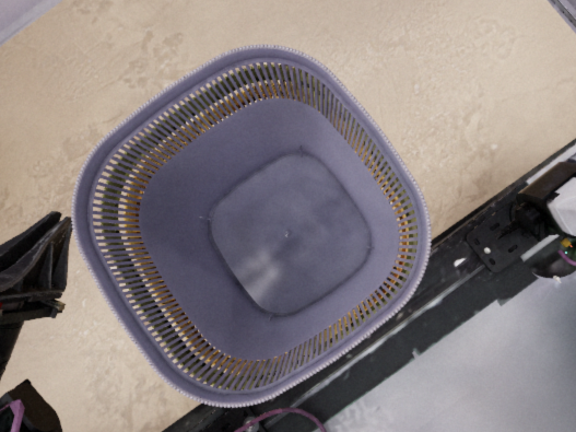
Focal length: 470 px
The camera sees the grey container @ 265,258 at a depth of 25.9 in.
The z-distance from the camera to point 342,271 is 25.4 in.
When point 516,299 and point 175,150 are compared by camera distance, the farther is point 516,299.
The 3D distance between the grey container @ 265,258 and point 519,293 comes to 15.0 in.
From the viewpoint of this photo, point 298,88 is 17.0 in away.
